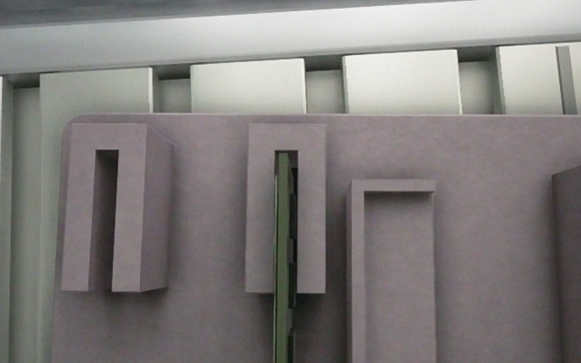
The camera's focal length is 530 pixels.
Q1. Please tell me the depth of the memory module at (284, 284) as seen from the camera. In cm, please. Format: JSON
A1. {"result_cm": 10}

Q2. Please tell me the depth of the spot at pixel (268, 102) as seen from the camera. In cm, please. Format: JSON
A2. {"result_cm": 14}

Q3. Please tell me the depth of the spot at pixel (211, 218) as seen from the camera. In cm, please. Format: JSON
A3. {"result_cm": 13}

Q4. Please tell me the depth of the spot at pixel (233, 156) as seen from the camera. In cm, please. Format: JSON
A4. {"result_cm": 13}

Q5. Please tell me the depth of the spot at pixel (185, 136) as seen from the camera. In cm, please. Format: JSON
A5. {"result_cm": 13}

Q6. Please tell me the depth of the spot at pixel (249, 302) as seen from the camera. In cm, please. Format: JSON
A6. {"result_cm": 13}

